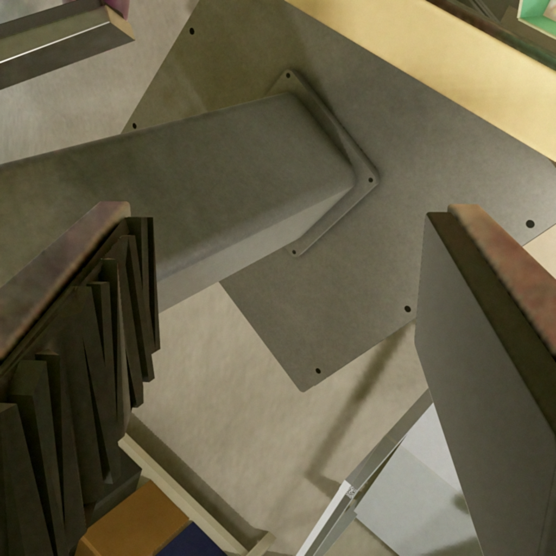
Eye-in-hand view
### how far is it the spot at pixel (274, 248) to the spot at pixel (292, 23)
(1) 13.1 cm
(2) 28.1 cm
2

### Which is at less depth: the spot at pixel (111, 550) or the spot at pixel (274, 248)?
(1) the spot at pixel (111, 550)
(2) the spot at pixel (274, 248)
2

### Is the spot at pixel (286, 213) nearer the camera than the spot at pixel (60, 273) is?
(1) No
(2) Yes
1

